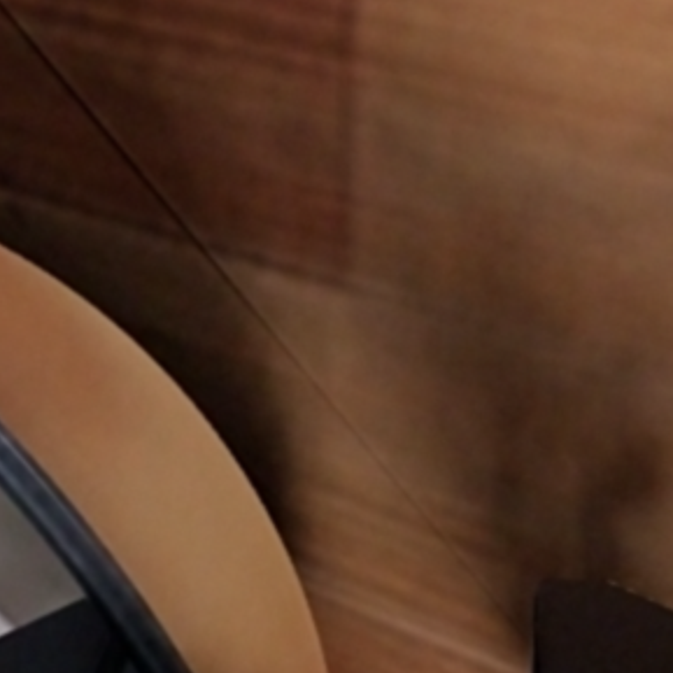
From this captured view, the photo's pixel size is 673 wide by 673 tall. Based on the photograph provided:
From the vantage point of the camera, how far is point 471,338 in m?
0.081

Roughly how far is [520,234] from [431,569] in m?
0.032

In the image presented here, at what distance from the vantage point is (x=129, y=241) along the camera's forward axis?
9.5cm

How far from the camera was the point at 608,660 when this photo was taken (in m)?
0.070

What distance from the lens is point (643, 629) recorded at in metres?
0.072

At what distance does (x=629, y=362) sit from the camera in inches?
2.93

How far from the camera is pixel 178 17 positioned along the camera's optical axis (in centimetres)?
8.2

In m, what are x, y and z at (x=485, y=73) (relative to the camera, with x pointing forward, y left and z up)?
(0.071, -0.010, 0.017)

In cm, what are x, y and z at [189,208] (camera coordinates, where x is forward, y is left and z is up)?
(9.0, 1.1, 1.0)

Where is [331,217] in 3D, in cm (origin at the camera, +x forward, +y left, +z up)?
(8.3, 0.0, 0.9)

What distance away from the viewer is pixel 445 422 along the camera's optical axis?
8.5 centimetres

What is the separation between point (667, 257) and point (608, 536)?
0.023 m

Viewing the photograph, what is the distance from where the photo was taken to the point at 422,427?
0.284ft

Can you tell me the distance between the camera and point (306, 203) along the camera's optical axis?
0.083 meters
